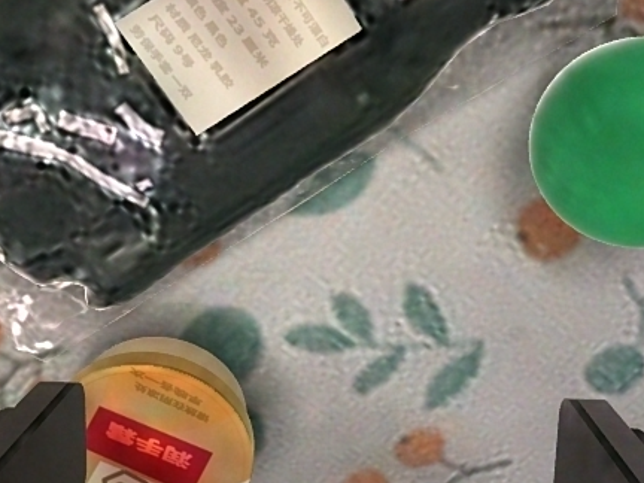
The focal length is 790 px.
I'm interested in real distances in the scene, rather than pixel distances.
- the point at (18, 464) / the point at (130, 263) distance: 15 centimetres.
- the point at (582, 145) / the point at (157, 14) distance: 13 centimetres.
- the point at (403, 108) / the point at (193, 383) distance: 11 centimetres.
